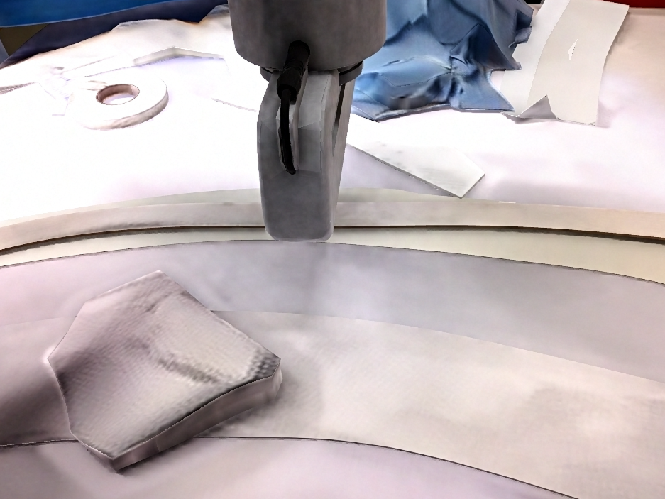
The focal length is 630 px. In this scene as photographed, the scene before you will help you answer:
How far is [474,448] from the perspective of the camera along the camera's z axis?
0.313 m

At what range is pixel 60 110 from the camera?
0.615m

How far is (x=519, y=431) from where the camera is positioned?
1.046ft

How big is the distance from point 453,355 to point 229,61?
17.32 inches

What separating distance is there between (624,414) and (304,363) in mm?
172

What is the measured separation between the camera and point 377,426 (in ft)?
1.072

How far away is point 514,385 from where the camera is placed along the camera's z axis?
340 mm

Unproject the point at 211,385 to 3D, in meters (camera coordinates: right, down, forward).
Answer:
(-0.063, 0.071, 0.331)

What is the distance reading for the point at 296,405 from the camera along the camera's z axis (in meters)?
0.340

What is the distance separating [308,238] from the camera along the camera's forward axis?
33.7cm

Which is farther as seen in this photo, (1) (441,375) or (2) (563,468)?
(1) (441,375)

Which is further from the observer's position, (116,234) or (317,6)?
(116,234)

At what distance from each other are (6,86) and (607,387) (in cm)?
63.0

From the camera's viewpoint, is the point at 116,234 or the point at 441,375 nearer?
the point at 441,375

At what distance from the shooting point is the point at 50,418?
0.345m

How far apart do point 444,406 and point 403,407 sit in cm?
2.2

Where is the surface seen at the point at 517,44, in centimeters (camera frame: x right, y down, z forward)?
(19.2, -21.3, 65.7)
